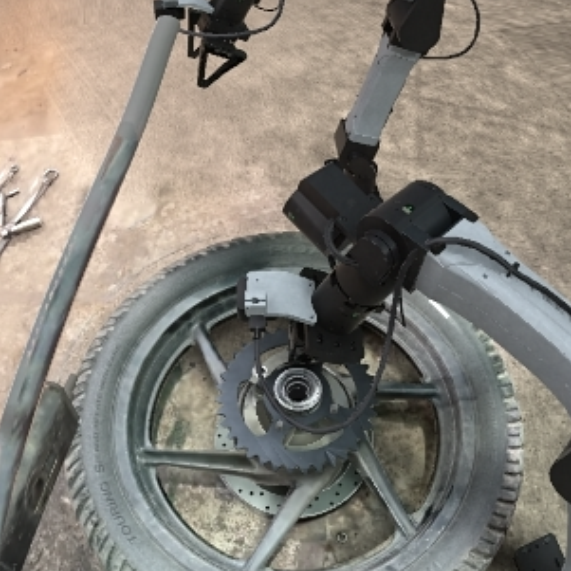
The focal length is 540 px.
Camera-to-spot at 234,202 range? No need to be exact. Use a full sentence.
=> Looking through the camera, the spot at 234,202 is about 103 centimeters away.
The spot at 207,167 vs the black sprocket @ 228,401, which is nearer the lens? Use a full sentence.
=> Comparing the spot at 207,167 and the black sprocket @ 228,401, the smaller distance from the camera belongs to the black sprocket @ 228,401.
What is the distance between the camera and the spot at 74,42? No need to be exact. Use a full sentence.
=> Relative to the camera, the spot at 74,42 sits at a depth of 149 centimeters.
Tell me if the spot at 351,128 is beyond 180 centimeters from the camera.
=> Nope
